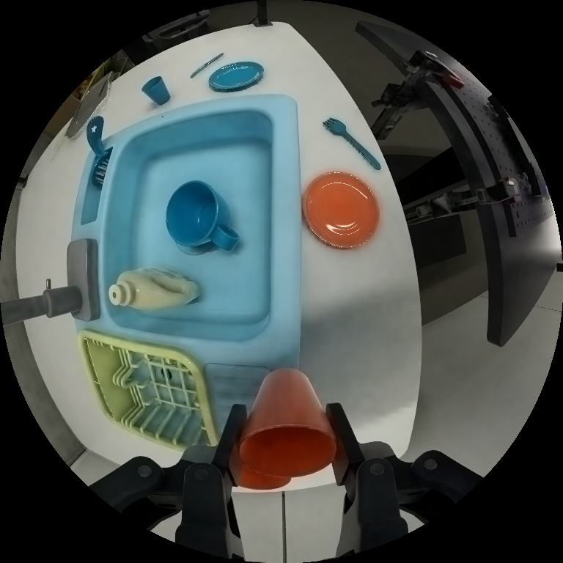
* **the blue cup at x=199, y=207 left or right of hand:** Left.
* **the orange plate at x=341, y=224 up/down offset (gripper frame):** Up 12.7 cm.
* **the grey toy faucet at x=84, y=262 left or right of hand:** Left.
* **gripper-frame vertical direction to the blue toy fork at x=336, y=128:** Up.
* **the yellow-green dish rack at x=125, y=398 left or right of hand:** Left.
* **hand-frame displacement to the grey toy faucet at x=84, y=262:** Left 18.9 cm; up 8.4 cm; forward 4.1 cm.
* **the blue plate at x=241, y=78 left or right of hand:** Left.
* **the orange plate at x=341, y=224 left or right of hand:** Right.
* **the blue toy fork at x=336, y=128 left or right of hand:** Right.
